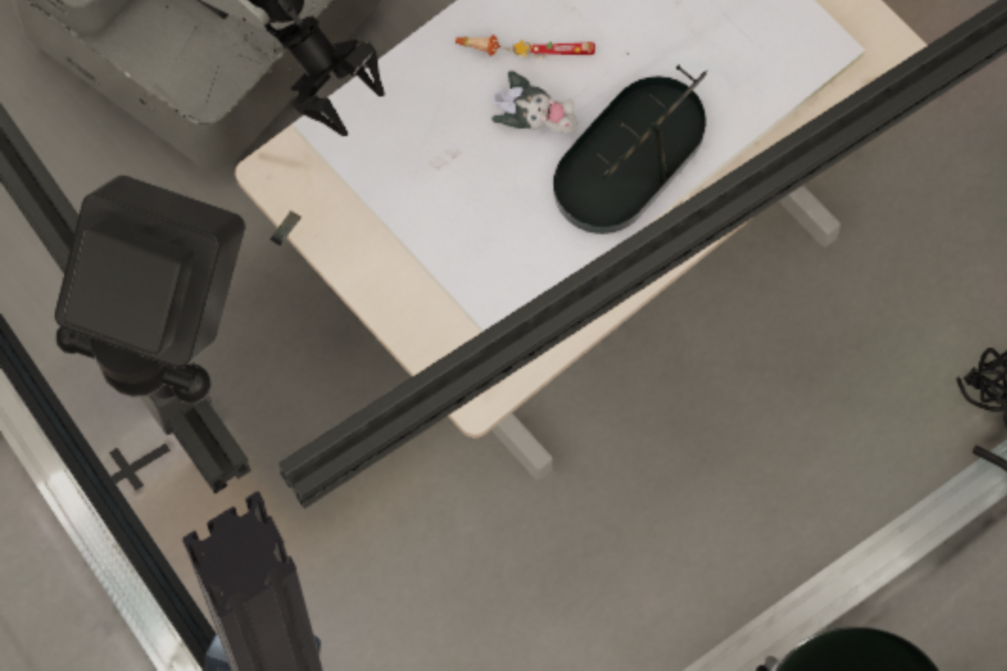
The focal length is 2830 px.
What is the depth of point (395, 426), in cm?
261.2
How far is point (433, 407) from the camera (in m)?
2.620
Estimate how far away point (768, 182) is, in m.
2.725
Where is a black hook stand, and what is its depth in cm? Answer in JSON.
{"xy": [647, 121], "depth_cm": 453.2}
